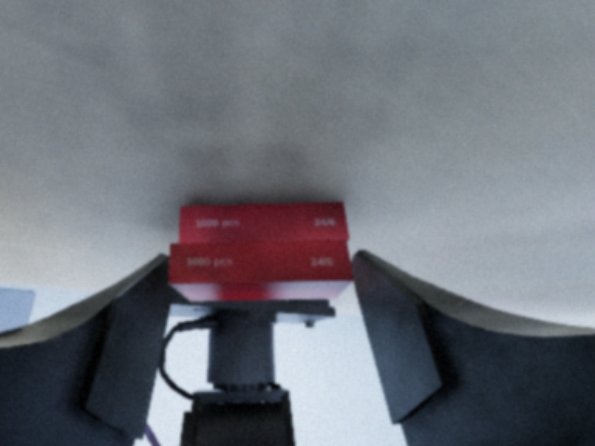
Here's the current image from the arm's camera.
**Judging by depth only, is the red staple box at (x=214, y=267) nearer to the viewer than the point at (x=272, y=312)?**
yes

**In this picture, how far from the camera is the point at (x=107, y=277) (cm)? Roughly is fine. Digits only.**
24

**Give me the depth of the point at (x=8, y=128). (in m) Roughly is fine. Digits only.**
0.08

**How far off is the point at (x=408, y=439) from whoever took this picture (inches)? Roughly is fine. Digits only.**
5

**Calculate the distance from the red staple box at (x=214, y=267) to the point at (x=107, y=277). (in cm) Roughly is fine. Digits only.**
16

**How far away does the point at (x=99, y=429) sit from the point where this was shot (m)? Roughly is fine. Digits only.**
0.08

